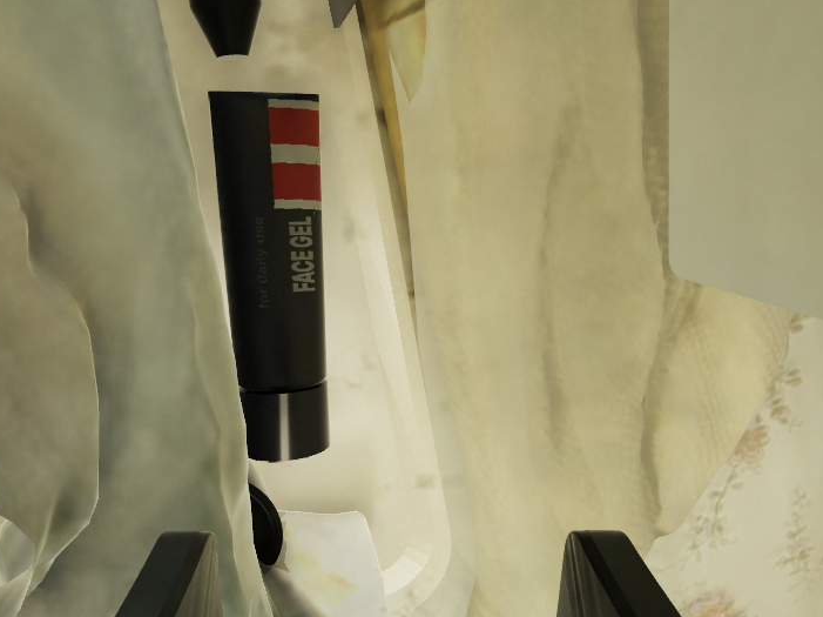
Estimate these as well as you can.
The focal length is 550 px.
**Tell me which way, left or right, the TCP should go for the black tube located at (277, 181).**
left

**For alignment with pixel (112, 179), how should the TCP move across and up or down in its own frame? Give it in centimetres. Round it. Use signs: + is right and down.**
-5, -5

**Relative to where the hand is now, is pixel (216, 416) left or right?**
left

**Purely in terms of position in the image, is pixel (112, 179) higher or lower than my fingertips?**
Higher

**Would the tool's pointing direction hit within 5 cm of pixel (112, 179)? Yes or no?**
No

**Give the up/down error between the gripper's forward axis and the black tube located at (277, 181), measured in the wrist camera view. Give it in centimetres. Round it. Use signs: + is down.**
-5

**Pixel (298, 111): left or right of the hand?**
left

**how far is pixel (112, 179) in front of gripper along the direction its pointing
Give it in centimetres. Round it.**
4

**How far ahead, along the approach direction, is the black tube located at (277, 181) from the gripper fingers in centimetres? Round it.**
12

